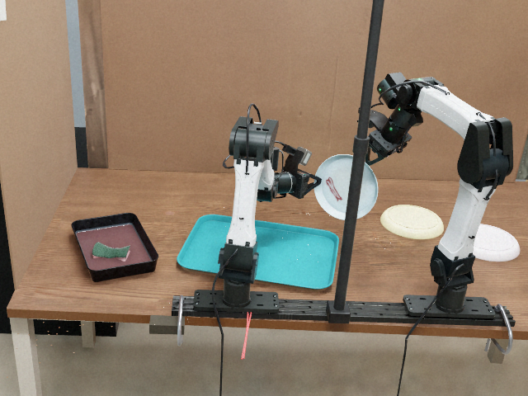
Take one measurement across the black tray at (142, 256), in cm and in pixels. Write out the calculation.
Actual span ≈ 18.6 cm
Edges: (80, 252), (150, 239)
Span in pixels = √((150 - 80)² + (252 - 239)²) = 71 px
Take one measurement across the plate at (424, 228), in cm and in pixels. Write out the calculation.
Actual span ≈ 17.8 cm
Edges: (381, 216), (443, 227)
Span in pixels = √((443 - 381)² + (227 - 216)²) = 63 px
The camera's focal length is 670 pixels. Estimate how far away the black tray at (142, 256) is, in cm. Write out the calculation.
Distance from the camera = focal length · actual span / span in pixels = 670 · 18.6 / 71 = 175.5 cm
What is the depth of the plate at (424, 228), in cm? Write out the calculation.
Distance from the camera = focal length · actual span / span in pixels = 670 · 17.8 / 63 = 189.3 cm
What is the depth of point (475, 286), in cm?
169.7
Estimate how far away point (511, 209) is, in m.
2.082
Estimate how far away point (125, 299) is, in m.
1.611
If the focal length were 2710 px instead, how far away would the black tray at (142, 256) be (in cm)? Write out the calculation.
Distance from the camera = focal length · actual span / span in pixels = 2710 · 18.6 / 71 = 709.9 cm
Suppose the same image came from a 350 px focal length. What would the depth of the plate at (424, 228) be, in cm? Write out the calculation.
Distance from the camera = focal length · actual span / span in pixels = 350 · 17.8 / 63 = 98.9 cm
